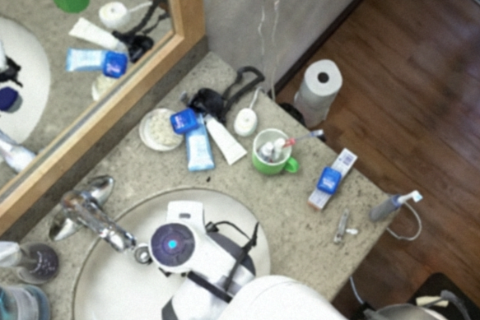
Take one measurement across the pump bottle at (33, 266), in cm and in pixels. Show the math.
True size: about 7.7 cm
Endpoints: (26, 281), (46, 243)
Size in pixels = sqrt((46 - 26)^2 + (281 - 243)^2) = 43 px
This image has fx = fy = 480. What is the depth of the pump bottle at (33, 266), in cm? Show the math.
Distance = focal length * true size / size in pixels = 480 * 7.7 / 43 = 86.0 cm
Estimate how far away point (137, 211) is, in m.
1.061
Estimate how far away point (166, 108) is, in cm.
102.6
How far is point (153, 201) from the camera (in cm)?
106.3
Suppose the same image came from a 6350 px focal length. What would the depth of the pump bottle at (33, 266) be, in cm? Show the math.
Distance = focal length * true size / size in pixels = 6350 * 7.7 / 43 = 1137.1 cm
